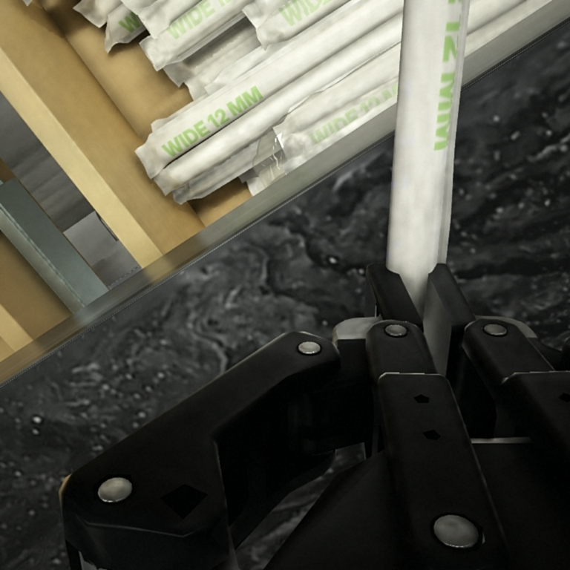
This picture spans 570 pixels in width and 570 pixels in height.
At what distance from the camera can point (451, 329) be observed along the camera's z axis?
135 mm

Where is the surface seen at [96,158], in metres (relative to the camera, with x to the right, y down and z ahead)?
(-0.084, -0.057, 0.281)

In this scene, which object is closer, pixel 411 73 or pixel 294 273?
pixel 411 73

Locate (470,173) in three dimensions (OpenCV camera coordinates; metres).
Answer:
(0.060, -0.036, 0.201)

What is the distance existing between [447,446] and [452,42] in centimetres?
9.1

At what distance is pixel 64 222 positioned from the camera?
3.646 feet

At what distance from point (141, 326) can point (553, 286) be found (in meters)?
0.14

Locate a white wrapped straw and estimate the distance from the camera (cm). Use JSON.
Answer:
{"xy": [428, 136], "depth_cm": 14.3}

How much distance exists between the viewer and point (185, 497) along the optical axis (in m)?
0.09

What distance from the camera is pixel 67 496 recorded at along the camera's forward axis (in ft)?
0.28

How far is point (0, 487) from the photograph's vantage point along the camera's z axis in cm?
25.2

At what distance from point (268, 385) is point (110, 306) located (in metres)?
0.14

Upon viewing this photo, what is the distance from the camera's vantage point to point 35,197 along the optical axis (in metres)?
1.09

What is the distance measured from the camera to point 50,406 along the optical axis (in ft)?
0.78

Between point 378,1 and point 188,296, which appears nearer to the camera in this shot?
point 188,296

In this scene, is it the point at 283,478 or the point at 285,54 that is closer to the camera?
the point at 283,478

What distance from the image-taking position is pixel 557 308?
0.718 ft
